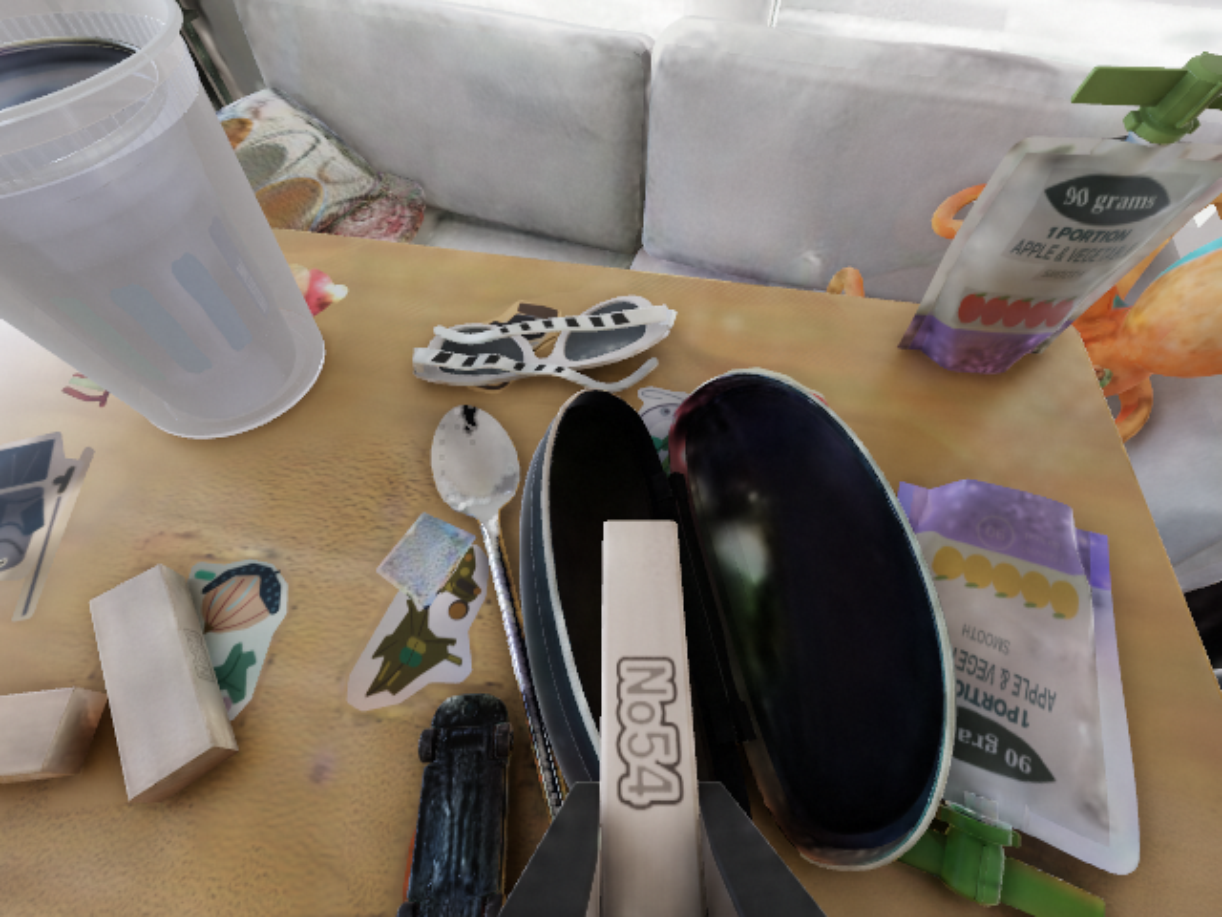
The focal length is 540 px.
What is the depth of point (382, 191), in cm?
119.2
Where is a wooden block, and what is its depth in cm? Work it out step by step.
Pixel: (638, 814)
Opposite edges: (601, 719), (693, 719)
Span in the image = 693 - 601 = 92 px
Actual span ~ 1.4 cm
Distance = focal length * actual span / span in the image = 540 * 1.4 / 92 = 8.2 cm
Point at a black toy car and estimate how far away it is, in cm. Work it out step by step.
Pixel: (451, 749)
Opposite edges: (420, 804), (507, 808)
Span in the image = sqrt((507 - 420)**2 + (808 - 804)**2) = 87 px
Actual span ~ 2.5 cm
Distance = focal length * actual span / span in the image = 540 * 2.5 / 87 = 15.5 cm
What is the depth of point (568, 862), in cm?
6.6
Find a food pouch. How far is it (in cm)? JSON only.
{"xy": [1022, 239], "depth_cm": 21.2}
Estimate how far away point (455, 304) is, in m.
0.300
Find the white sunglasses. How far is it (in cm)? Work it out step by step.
Pixel: (590, 341)
Opposite edges: (416, 378), (668, 336)
Span in the image = sqrt((668 - 416)**2 + (378 - 336)**2) = 255 px
Actual span ~ 12.3 cm
Distance = focal length * actual span / span in the image = 540 * 12.3 / 255 = 26.0 cm
